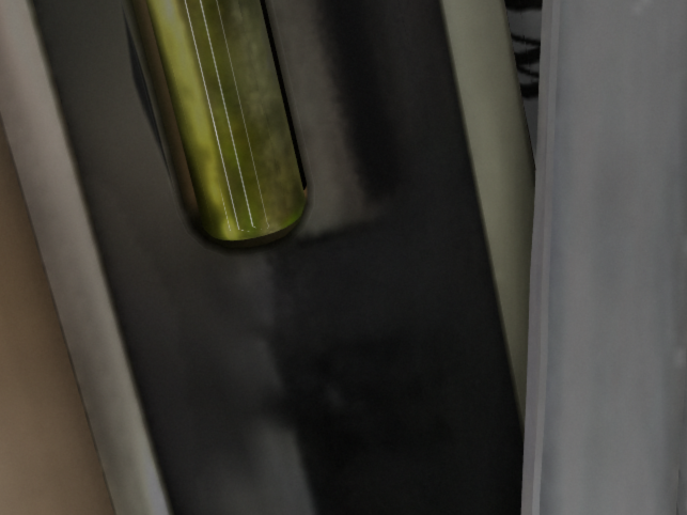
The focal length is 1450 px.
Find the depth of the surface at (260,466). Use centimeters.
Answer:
12.9
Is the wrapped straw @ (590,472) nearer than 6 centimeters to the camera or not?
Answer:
no
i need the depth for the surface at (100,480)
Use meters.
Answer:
0.146
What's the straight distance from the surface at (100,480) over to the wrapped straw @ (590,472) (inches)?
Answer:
2.1
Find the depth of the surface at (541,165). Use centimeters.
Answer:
11.5
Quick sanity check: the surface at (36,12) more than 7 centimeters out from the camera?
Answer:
yes
